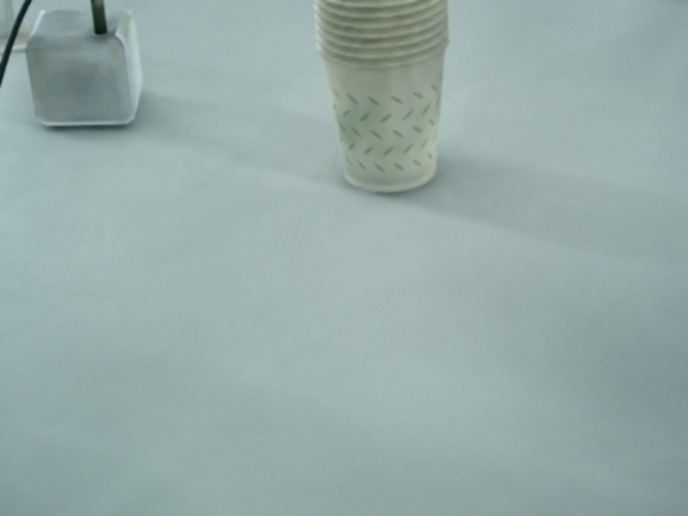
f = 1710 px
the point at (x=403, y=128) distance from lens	97.4 centimeters
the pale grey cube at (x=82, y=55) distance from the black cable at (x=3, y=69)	14.9 centimeters
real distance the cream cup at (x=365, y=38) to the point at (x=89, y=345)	22.9 centimeters
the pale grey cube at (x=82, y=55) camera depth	108.0 centimeters
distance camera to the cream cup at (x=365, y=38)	94.3 centimeters
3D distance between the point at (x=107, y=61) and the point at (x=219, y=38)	16.6 centimeters
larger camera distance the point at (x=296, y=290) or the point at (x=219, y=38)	the point at (x=219, y=38)
